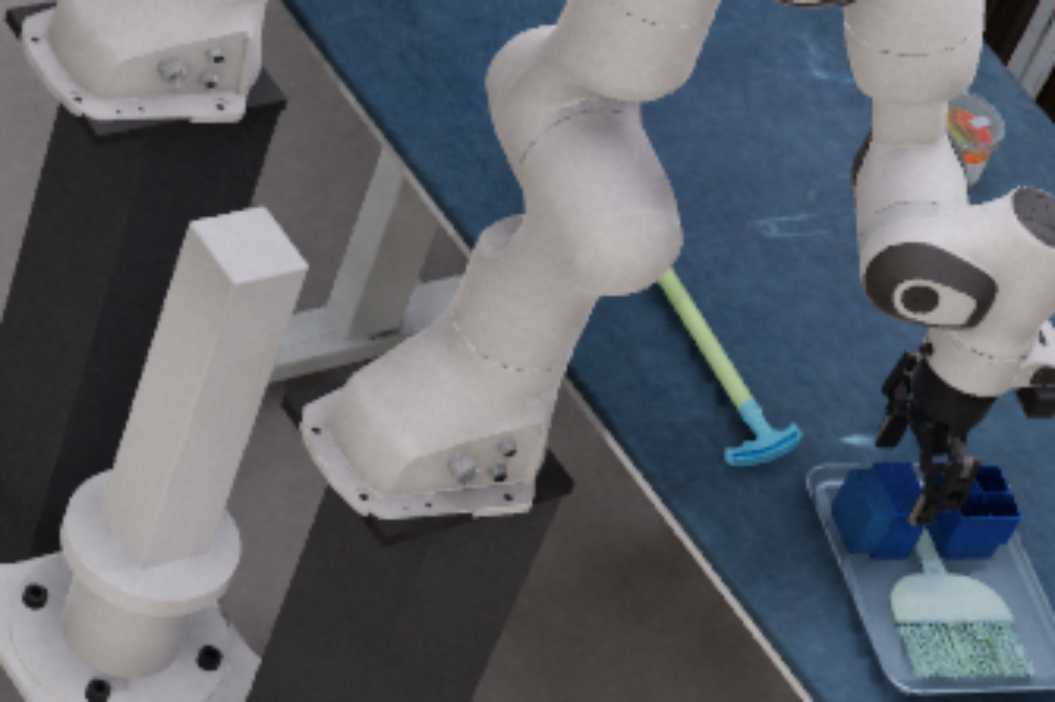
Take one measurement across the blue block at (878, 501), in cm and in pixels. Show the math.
Actual span ≈ 8.8 cm
Edges: (878, 462), (878, 560)
Span in the image = 560 − 462 = 98 px
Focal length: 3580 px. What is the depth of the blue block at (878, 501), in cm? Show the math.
Distance = focal length × actual span / span in the image = 3580 × 8.8 / 98 = 321.5 cm
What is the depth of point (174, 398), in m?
3.271
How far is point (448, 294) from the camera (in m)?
4.303
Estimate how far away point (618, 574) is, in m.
4.160
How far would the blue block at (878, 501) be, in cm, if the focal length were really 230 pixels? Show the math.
Distance = focal length × actual span / span in the image = 230 × 8.8 / 98 = 20.7 cm
